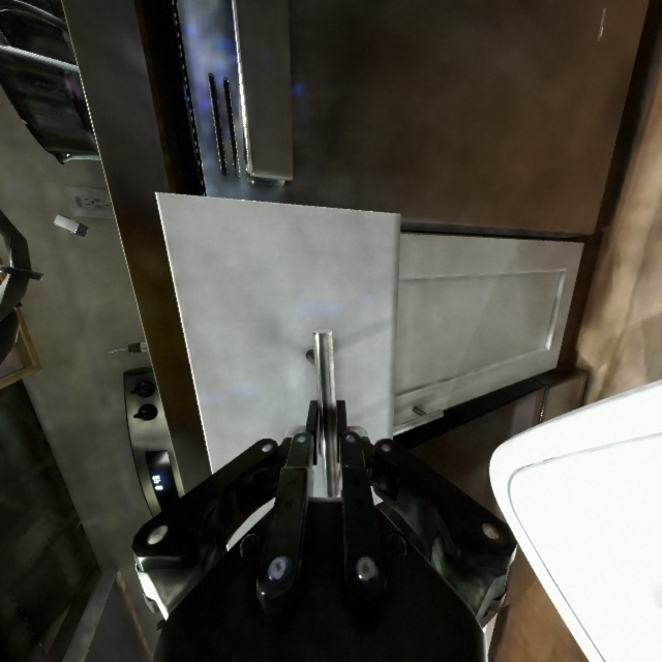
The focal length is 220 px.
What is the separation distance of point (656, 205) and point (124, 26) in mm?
886

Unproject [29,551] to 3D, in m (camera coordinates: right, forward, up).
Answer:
(-0.777, 0.570, -0.569)

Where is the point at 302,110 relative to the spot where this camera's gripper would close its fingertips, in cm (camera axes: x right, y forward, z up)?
(-2.5, 4.6, 27.1)

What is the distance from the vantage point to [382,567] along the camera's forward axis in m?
0.064

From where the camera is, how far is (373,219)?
0.170 metres

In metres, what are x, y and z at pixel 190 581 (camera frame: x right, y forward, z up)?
(-0.043, 0.069, -0.078)

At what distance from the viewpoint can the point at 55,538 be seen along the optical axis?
64.5cm

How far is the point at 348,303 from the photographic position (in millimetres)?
176

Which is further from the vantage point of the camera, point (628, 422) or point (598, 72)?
point (598, 72)

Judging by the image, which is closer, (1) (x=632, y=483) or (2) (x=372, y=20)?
(1) (x=632, y=483)

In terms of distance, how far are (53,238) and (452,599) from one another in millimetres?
980

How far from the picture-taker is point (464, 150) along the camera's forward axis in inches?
11.76

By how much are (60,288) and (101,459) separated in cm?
55.8

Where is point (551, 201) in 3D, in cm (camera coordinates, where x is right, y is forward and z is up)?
(40.0, 40.1, 23.5)

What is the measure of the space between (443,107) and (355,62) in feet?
0.408

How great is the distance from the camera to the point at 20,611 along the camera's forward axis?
1.740 ft

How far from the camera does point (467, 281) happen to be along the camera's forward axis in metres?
0.369

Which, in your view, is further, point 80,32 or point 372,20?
point 372,20

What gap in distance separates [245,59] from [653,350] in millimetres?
880

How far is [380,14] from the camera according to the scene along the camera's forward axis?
8.72 inches

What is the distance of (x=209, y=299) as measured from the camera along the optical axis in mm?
136

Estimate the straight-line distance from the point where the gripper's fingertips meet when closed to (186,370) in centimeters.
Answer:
14.4

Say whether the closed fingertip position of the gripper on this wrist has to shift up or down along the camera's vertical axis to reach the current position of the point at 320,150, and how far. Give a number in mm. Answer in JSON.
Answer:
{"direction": "up", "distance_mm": 244}

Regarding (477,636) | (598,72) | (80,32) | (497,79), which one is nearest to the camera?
(477,636)

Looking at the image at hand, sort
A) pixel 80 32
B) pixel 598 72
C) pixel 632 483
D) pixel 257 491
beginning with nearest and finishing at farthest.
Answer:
pixel 257 491
pixel 80 32
pixel 632 483
pixel 598 72

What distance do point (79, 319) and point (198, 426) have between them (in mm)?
730

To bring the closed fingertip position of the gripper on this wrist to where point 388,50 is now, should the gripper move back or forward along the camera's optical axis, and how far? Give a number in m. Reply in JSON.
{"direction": "forward", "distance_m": 0.066}
